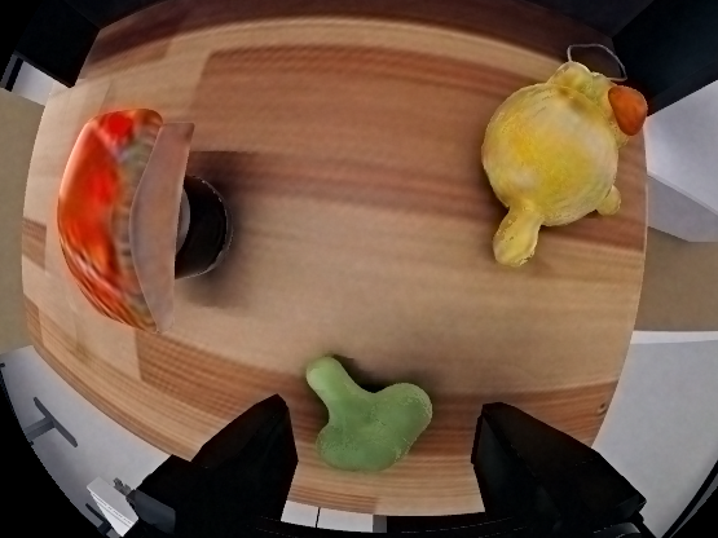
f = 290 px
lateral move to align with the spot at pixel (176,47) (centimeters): 10.0 left
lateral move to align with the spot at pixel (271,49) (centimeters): 4.5 left
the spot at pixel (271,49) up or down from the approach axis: up
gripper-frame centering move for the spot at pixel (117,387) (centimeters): 14.1 left, 2.3 down
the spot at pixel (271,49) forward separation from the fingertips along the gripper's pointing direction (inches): 0.8
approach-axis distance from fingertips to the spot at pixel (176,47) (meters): 0.020
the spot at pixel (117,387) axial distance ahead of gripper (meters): 0.018
